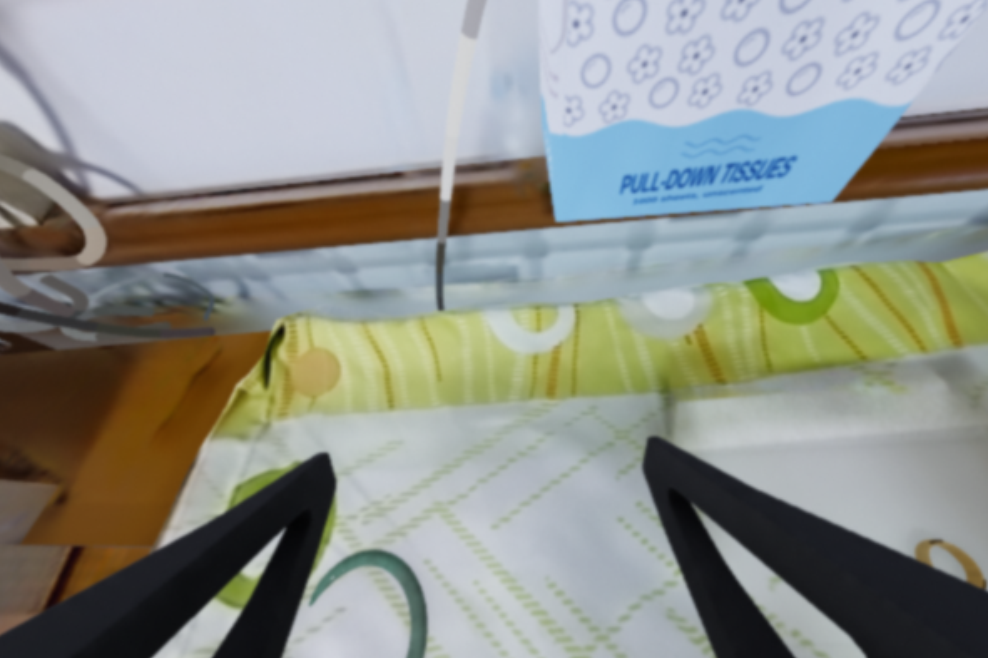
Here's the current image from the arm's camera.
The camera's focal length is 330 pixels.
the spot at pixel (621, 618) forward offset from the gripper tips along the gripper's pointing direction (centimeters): 1.3
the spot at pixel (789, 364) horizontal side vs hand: right
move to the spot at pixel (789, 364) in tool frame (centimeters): 20.6 to the right / 3.3 down / 10.4 forward
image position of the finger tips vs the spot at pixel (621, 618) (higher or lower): higher
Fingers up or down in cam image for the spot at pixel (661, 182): up
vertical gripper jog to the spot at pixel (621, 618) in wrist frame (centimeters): 12.3 down
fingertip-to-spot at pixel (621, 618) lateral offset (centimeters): 6.5 to the right
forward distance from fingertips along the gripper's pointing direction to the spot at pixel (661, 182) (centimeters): 9.4
